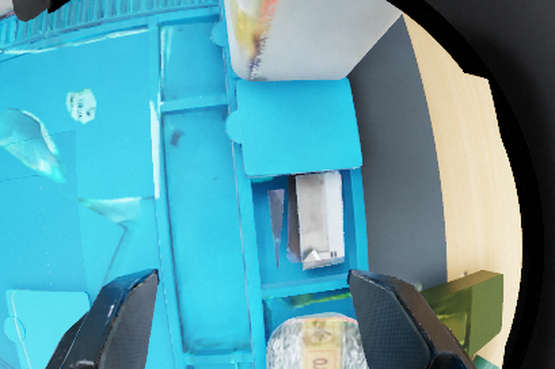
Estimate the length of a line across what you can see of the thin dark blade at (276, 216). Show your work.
True size ≈ 2.8 cm
Opposite edges: (276, 190), (276, 258)
Size in the image = 258 - 190 = 68 px
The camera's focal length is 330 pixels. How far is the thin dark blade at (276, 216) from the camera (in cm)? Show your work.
Distance from the camera = focal length × true size / size in the image = 330 × 2.8 / 68 = 13.6 cm
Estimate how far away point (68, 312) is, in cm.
13.3
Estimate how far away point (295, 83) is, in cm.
12.6
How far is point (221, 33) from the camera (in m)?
0.126
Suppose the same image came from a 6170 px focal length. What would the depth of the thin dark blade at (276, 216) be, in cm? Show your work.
Distance from the camera = focal length × true size / size in the image = 6170 × 2.8 / 68 = 254.1 cm
